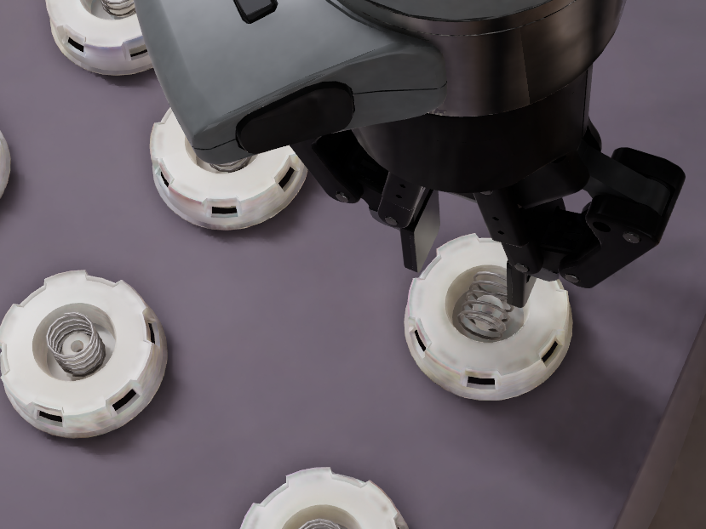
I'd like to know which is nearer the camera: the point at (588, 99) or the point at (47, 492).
the point at (588, 99)

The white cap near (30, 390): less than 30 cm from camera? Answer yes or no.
no

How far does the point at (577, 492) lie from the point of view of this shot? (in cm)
60.4 cm

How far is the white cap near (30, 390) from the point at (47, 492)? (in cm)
3.9 cm

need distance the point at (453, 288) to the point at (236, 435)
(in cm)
10.1 cm

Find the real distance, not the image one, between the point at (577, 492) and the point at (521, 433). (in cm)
3.1 cm

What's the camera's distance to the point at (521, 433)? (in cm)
61.6 cm

